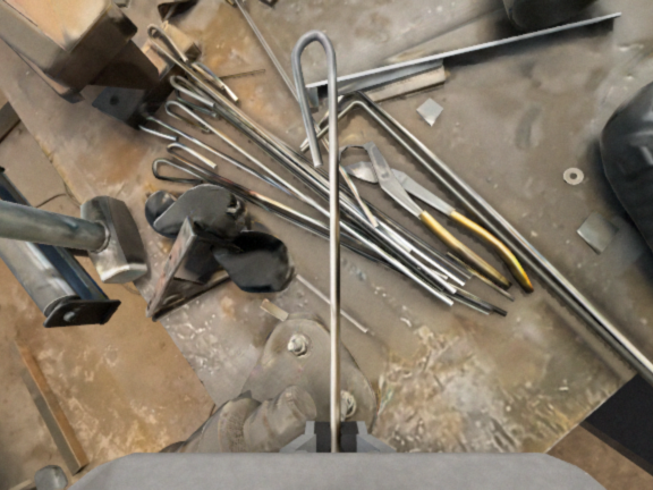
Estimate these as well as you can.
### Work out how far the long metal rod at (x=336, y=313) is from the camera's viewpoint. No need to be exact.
0.17 m.

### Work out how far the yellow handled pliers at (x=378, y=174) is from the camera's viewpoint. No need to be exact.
0.33 m.

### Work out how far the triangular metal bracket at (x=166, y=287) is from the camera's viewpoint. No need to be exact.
0.32 m.

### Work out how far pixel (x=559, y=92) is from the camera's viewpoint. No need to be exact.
0.32 m.

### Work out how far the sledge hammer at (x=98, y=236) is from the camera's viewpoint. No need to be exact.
0.33 m.

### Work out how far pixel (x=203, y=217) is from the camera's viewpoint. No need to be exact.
0.30 m.

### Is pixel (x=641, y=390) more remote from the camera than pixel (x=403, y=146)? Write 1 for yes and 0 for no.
1

